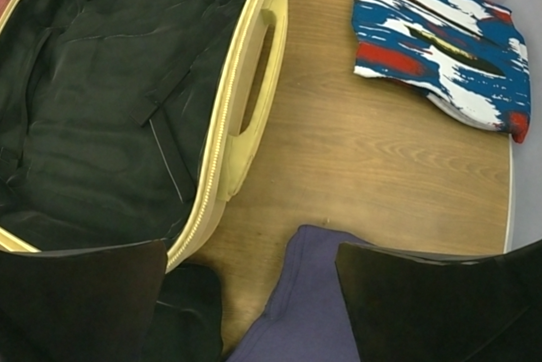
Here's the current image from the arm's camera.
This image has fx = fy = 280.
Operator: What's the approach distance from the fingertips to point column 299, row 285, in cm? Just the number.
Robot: 6.3
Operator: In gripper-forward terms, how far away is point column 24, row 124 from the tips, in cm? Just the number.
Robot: 23.1
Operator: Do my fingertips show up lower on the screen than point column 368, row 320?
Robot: no
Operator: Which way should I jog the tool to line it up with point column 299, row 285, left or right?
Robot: right
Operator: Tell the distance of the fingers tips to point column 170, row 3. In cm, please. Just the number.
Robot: 34.7
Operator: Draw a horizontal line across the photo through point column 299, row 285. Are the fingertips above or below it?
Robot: above
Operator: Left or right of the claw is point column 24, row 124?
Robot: left
